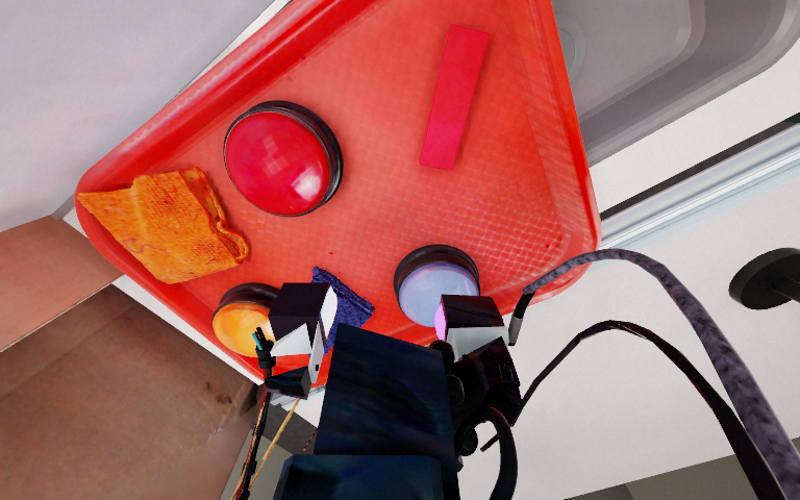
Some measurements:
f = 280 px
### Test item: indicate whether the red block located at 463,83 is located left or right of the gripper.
right

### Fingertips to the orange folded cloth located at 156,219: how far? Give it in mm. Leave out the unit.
199

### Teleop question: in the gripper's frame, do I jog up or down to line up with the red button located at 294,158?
up

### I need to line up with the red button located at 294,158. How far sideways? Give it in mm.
left by 61

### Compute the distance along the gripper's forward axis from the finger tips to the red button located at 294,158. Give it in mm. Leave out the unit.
59

